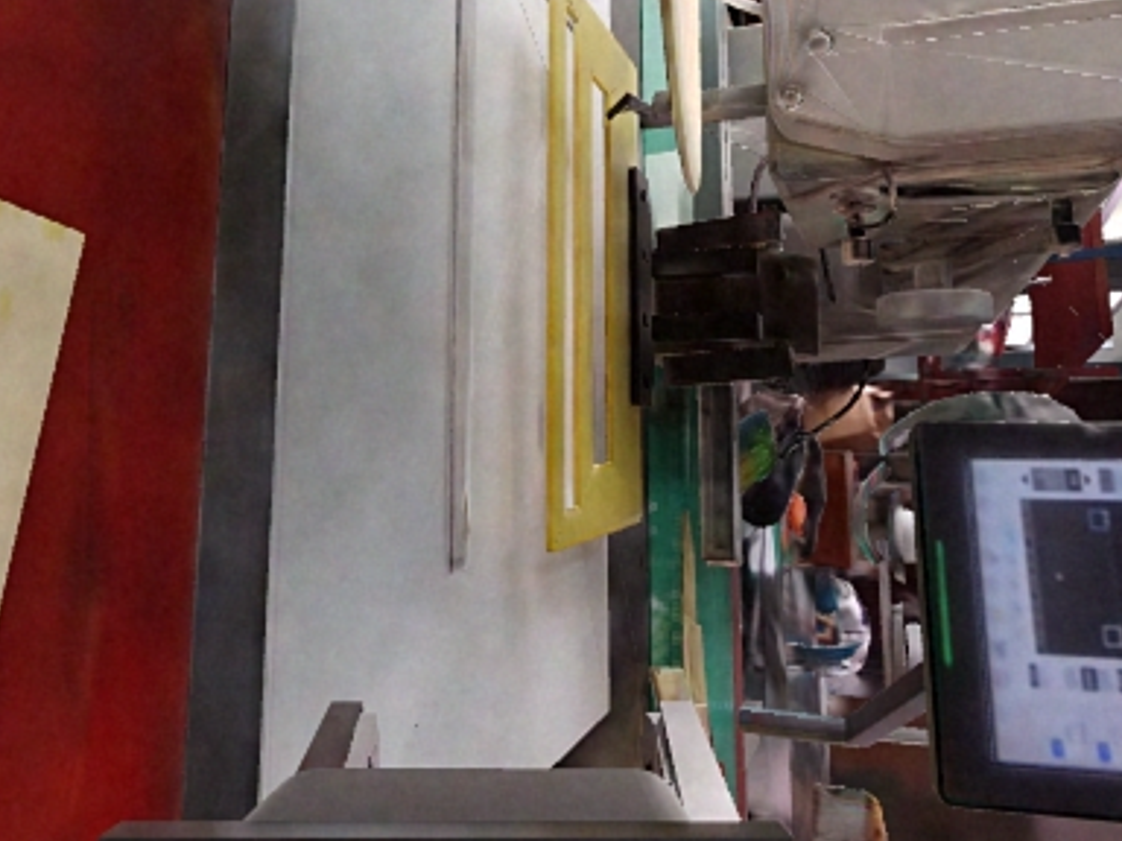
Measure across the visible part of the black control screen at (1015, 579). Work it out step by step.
Actual size ≈ 23.5 cm
Endpoints: (993, 811), (1033, 394)
Size in pixels = sqrt((1033 - 993)^2 + (811 - 394)^2) = 419 px
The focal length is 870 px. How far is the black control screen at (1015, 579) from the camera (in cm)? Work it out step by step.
Distance from the camera = focal length * actual size / size in pixels = 870 * 23.5 / 419 = 48.8 cm
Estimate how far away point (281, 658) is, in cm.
23.0
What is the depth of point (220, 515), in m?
0.216
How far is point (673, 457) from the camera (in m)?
0.640
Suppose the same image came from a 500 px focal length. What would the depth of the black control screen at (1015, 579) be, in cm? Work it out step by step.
Distance from the camera = focal length * actual size / size in pixels = 500 * 23.5 / 419 = 28.0 cm
